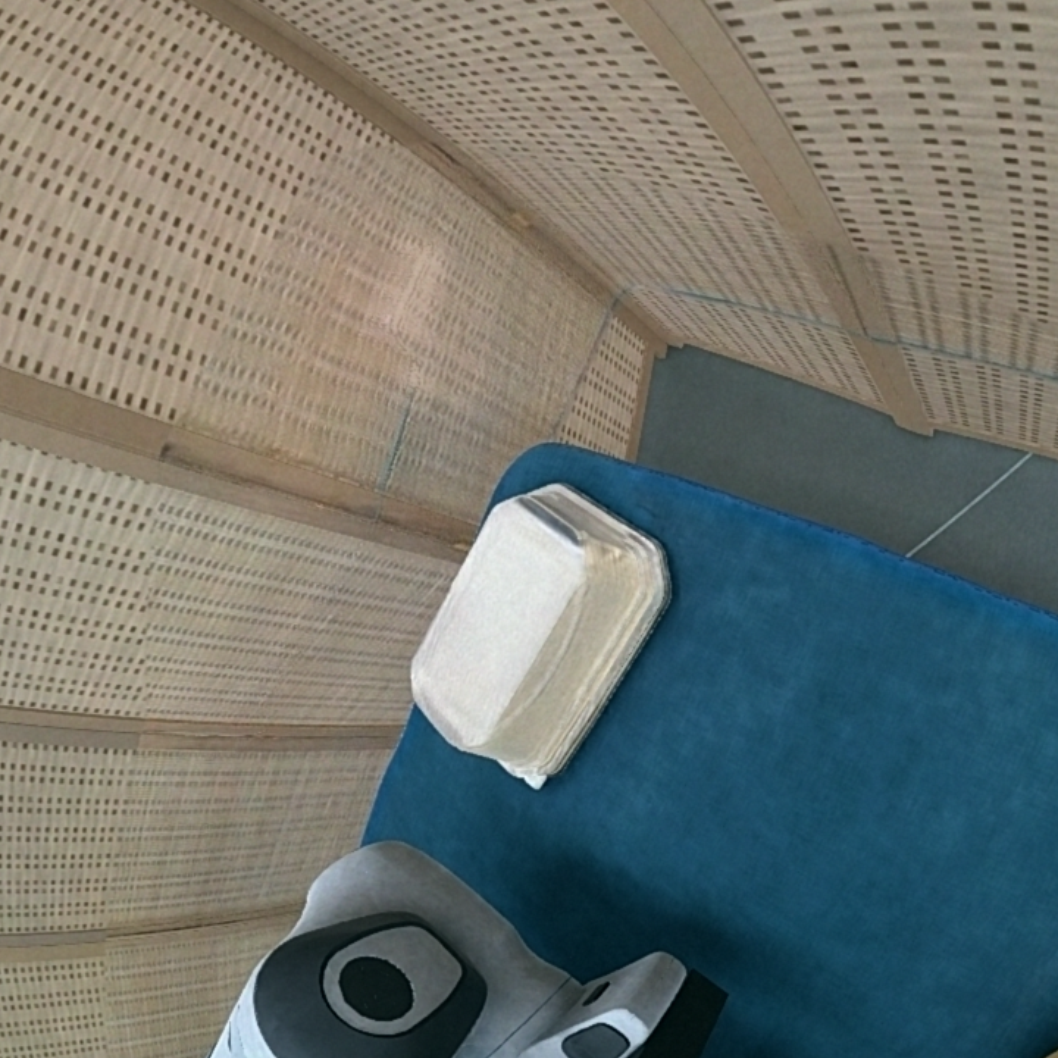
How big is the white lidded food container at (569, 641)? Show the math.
Actual size ≈ 17.6 cm
Edge pixels: (459, 749), (603, 512)
Size in pixels = √((603 − 459)² + (749 − 512)²) = 277 px
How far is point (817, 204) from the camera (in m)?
0.52
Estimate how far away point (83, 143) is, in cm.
42.6
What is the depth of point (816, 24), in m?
0.31
